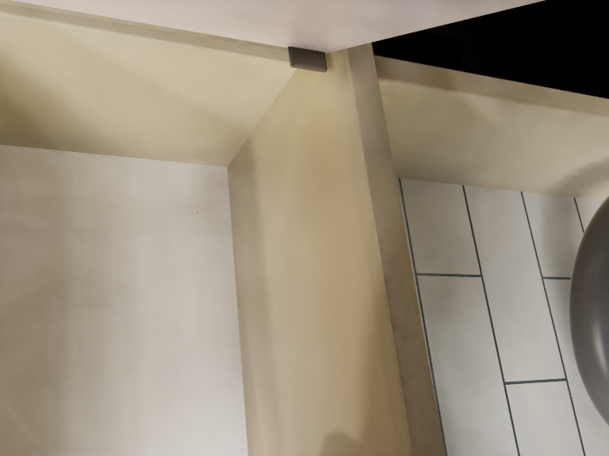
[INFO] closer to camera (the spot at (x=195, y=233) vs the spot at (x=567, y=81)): the spot at (x=195, y=233)
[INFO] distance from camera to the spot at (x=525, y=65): 1263 mm
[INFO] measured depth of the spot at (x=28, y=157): 245 mm
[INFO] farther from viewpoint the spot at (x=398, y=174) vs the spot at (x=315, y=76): the spot at (x=398, y=174)
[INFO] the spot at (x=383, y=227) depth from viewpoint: 169 mm
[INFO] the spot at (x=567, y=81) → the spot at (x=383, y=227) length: 1121 mm
